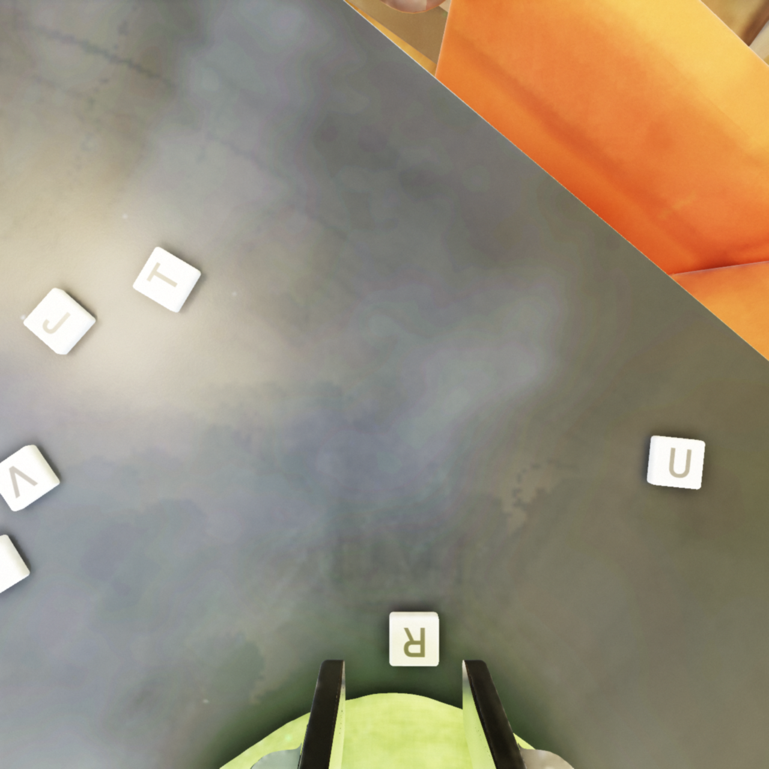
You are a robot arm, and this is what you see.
Prompt: Determine the physical width of the white tile seen at [410, 634]. I need it in metres. Number only.
Response: 0.019

Prompt: Guess how far the white tile seen at [410, 634] is from the lens. I need it in metres. Number only.
Response: 0.138

